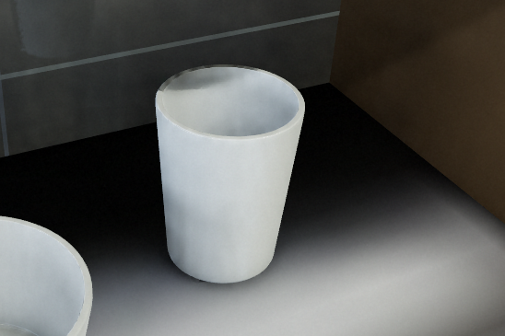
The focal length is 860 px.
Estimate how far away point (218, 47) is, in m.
0.658
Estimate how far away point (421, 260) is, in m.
0.546
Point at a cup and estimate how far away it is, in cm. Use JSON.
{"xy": [217, 196], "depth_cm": 47.2}
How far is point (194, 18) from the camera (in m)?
0.634
